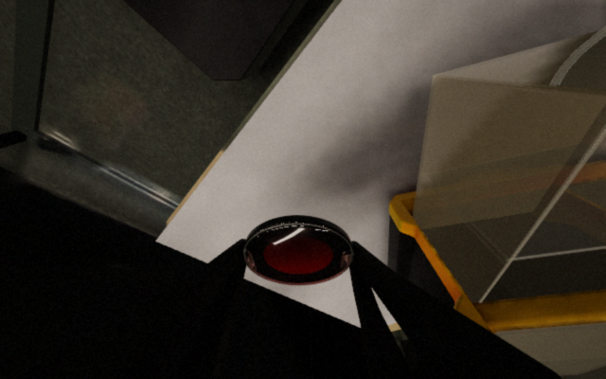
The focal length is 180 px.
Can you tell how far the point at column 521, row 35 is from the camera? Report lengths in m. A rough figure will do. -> 0.12
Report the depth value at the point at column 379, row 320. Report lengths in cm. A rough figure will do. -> 8
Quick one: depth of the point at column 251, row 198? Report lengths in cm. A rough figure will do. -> 20
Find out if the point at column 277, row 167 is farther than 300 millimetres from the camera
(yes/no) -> No
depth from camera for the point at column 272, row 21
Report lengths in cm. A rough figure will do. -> 49
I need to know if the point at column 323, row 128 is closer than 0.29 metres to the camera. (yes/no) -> Yes
